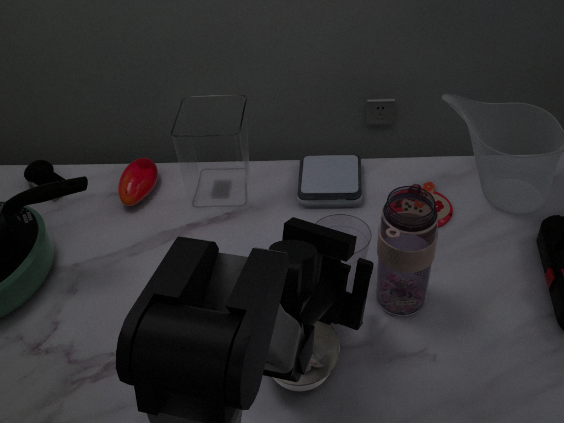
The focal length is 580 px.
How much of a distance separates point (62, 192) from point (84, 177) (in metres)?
0.040

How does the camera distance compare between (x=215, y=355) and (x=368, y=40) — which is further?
(x=368, y=40)

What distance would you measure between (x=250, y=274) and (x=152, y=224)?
2.251 feet

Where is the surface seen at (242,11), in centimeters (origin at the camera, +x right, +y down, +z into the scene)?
(-12.5, -63.2, 182.9)

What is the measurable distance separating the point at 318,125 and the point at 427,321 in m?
1.321

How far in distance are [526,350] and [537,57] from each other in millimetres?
1359

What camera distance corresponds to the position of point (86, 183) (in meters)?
0.893

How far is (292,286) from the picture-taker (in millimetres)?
651

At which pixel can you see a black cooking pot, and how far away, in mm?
(59, 187), 881 mm

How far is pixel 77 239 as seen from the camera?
3.463 ft

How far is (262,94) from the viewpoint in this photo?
2024 millimetres

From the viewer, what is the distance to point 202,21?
6.090 ft

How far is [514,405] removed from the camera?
761mm

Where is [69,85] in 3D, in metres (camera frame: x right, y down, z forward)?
(-0.750, -0.446, 2.037)

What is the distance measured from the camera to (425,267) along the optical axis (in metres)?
0.808

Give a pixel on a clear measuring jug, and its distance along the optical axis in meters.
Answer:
(504, 143), 1.075 meters

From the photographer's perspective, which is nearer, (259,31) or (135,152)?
(259,31)

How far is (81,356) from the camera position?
0.863 metres

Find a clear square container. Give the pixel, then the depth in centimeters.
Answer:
[212, 144], 99.4 centimeters

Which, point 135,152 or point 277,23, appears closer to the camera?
point 277,23

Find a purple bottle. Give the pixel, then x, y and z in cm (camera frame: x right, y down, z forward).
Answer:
(408, 258), at (17.2, 6.3, 78.7)
